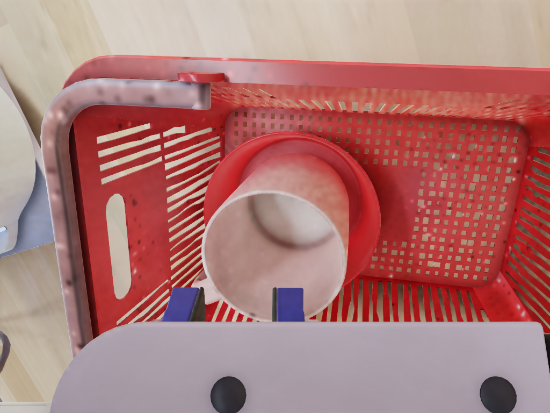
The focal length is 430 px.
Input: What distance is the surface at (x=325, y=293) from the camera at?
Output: Close to 9.7 inches.
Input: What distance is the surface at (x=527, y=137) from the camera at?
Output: Close to 11.3 inches.
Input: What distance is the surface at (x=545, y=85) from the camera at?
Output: Close to 6.0 inches.
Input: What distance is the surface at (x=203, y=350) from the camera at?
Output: Close to 2.9 inches.
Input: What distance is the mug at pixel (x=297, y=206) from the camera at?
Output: Close to 12.7 inches.
